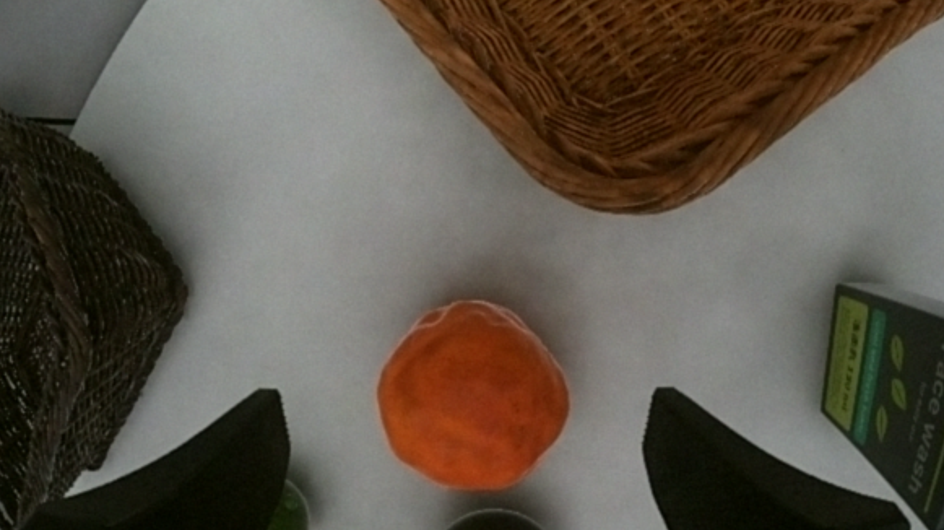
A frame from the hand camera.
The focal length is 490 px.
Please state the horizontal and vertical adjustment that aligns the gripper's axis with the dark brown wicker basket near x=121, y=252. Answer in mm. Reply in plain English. To center the dark brown wicker basket near x=121, y=252 on the tool axis, the gripper moves 172 mm left and 19 mm up.
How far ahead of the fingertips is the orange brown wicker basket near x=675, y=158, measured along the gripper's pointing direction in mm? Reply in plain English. The forward offset of the orange brown wicker basket near x=675, y=158 from the gripper's fingertips along the gripper's pointing direction is 25 mm.
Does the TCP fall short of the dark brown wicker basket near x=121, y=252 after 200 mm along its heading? no
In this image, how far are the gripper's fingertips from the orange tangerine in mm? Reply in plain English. Distance from the fingertips to the orange tangerine: 38 mm.
